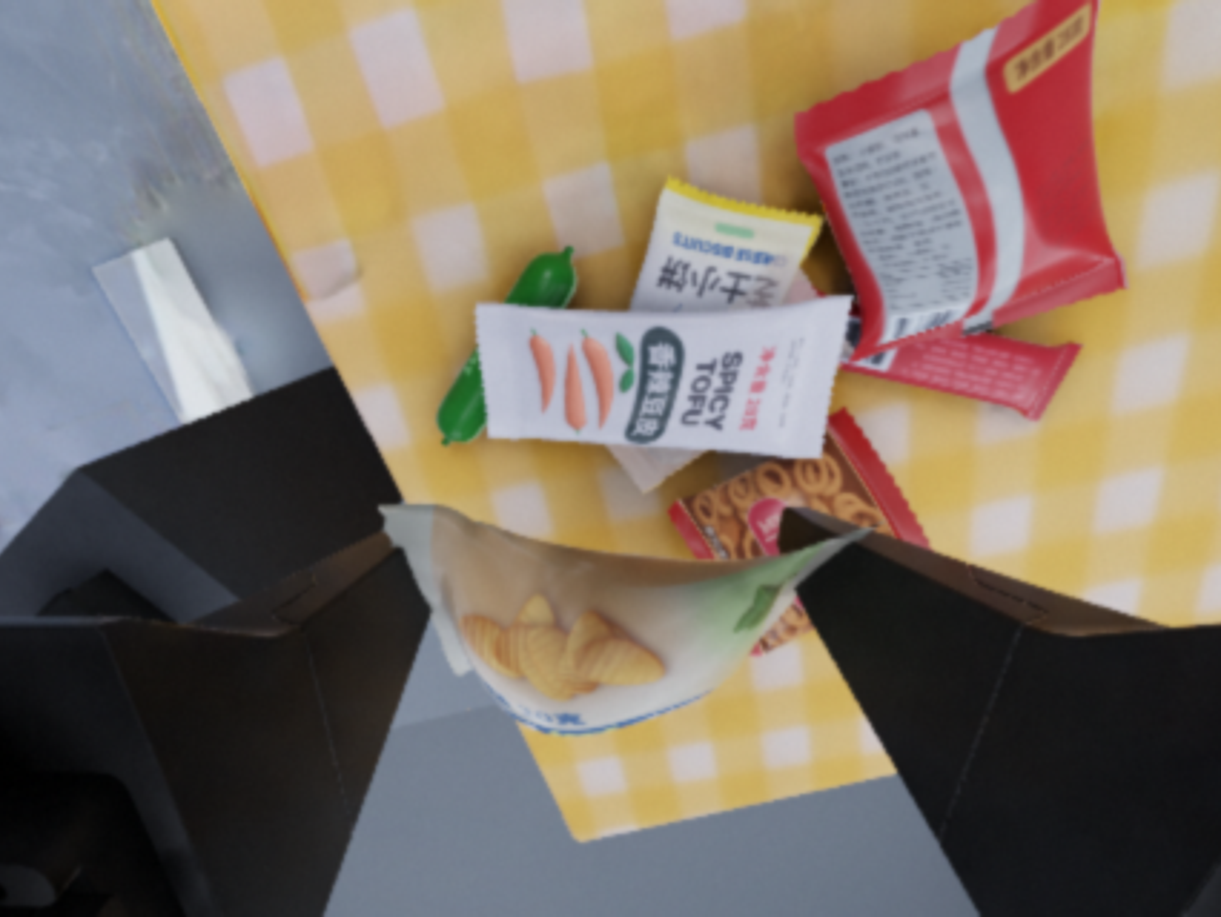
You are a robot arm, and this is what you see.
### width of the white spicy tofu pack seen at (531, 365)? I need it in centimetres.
About 5.1 cm across.

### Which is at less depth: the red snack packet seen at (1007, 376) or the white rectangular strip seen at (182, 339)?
It's the red snack packet.

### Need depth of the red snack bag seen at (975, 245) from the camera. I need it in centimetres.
16.3 cm or so.

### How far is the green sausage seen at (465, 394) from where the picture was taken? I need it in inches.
It's about 7.8 in away.

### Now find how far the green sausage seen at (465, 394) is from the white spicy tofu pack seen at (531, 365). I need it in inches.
Best guess: 1.2 in.

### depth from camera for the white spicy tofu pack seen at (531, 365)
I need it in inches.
It's about 7.4 in away.

